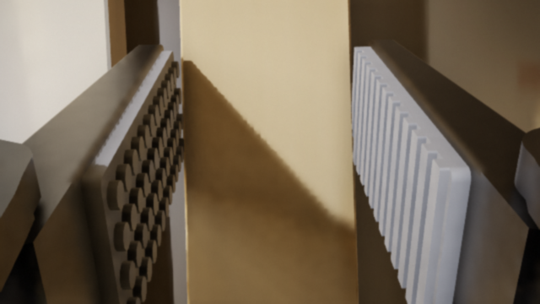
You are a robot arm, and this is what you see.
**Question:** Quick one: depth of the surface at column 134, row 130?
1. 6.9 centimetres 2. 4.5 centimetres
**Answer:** 1

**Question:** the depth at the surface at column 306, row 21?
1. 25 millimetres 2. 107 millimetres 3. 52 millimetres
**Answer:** 2

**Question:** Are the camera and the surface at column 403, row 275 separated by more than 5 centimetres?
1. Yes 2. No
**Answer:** 1

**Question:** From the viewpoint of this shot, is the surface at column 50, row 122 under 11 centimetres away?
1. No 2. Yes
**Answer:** 2

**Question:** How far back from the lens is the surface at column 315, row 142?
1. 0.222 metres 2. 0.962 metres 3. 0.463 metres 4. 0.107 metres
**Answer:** 4

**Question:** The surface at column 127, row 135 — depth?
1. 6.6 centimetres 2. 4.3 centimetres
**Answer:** 1

